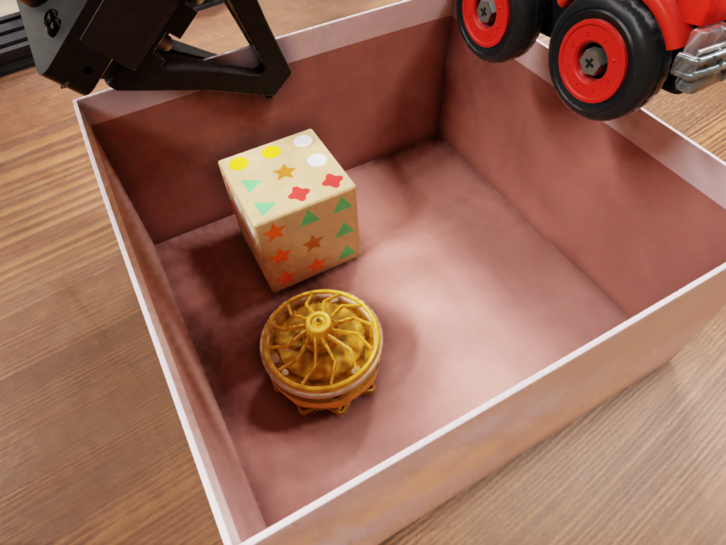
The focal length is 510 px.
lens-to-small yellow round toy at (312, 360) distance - 0.204m.
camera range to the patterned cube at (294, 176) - 0.233m.
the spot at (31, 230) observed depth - 0.289m.
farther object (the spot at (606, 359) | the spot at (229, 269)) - The spot at (229, 269).
